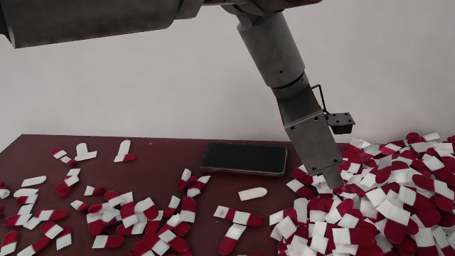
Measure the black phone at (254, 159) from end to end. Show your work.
True size ~ 16.9 cm
Edge pixels: (203, 155), (285, 162)
Apparent size = sqrt((285 - 203)**2 + (162 - 155)**2) = 82 px
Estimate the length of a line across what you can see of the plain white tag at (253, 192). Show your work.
True size ~ 5.0 cm
Edge pixels: (239, 196), (266, 190)
Apparent size = sqrt((266 - 239)**2 + (196 - 190)**2) = 28 px
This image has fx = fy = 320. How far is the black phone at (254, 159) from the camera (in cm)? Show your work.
Depth = focal length * true size / apparent size = 320 * 16.9 / 82 = 66.0 cm
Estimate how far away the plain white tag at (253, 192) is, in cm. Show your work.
Depth = focal length * true size / apparent size = 320 * 5.0 / 28 = 57.1 cm
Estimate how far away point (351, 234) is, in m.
0.424
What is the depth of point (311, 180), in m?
0.586
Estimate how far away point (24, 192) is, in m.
0.667
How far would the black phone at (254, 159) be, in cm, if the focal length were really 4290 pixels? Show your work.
Depth = focal length * true size / apparent size = 4290 * 16.9 / 82 = 884.2 cm
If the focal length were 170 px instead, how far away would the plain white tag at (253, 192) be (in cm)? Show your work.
Depth = focal length * true size / apparent size = 170 * 5.0 / 28 = 30.4 cm
